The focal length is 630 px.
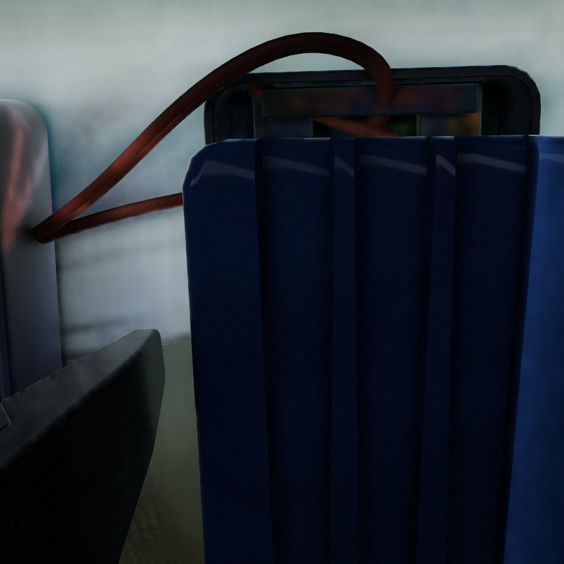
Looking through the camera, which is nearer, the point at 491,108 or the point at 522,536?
the point at 522,536

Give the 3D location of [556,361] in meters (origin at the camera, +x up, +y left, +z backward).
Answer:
(-0.012, -0.043, -0.097)

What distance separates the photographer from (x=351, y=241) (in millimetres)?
95

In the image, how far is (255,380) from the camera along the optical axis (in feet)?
0.34

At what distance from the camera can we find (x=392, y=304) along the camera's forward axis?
10.0 cm

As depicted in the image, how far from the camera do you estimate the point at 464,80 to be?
0.453ft

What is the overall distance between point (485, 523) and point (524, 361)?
1.24 inches

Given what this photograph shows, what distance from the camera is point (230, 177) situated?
9.4 centimetres

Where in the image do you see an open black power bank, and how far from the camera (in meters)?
(27, 352), 0.150 meters

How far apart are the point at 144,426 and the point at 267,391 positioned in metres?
0.02

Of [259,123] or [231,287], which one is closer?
[231,287]

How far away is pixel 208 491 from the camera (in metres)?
0.11

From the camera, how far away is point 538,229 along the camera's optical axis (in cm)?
9.2

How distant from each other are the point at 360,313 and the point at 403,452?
1.01 inches

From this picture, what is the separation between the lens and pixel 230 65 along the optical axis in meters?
0.11

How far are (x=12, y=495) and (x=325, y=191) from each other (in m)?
0.06

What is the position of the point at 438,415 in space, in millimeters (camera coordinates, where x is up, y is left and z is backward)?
(-21, -25, -101)
